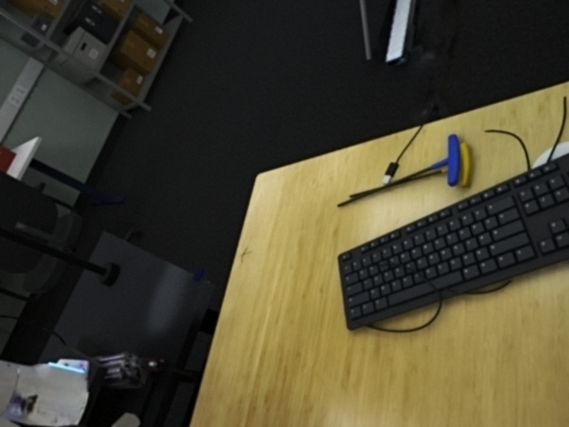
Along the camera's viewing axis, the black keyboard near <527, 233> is 0.589 meters out.
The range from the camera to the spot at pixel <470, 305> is 0.619 meters.
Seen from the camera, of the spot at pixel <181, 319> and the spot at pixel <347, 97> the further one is the spot at pixel <347, 97>.
